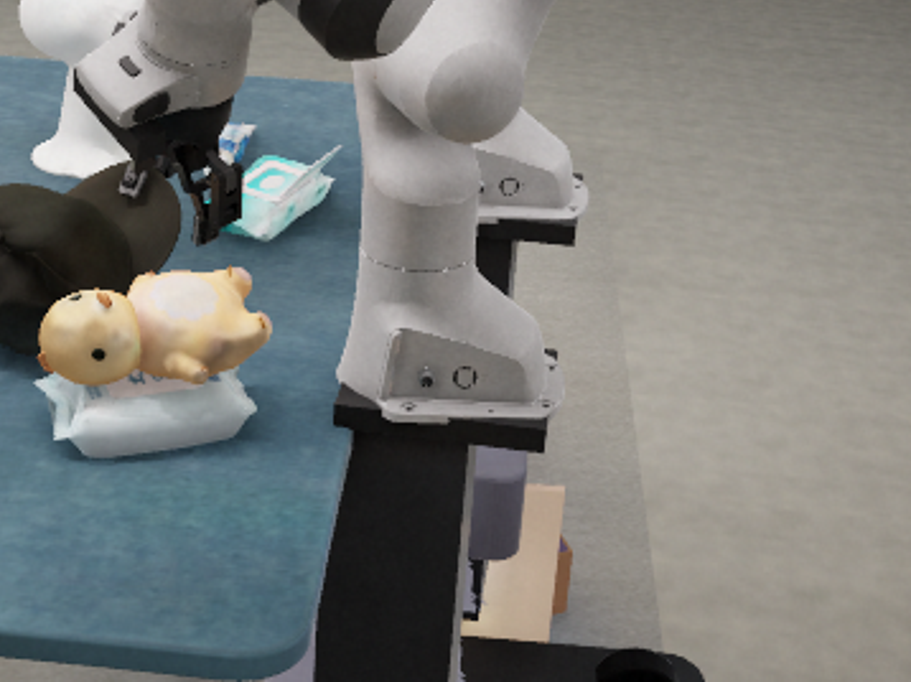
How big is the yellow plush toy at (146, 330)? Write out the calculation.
Actual size ≈ 21.3 cm
Endpoints: (40, 340), (269, 319)
Size in the image = √((269 − 40)² + (340 − 319)²) = 230 px
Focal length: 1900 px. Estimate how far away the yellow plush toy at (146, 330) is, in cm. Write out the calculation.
Depth = focal length × actual size ÷ size in the image = 1900 × 21.3 ÷ 230 = 176.0 cm
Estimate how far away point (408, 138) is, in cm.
177.8
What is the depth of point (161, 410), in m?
1.770
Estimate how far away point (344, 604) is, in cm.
193.8
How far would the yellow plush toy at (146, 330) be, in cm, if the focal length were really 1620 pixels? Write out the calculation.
Depth = focal length × actual size ÷ size in the image = 1620 × 21.3 ÷ 230 = 150.0 cm
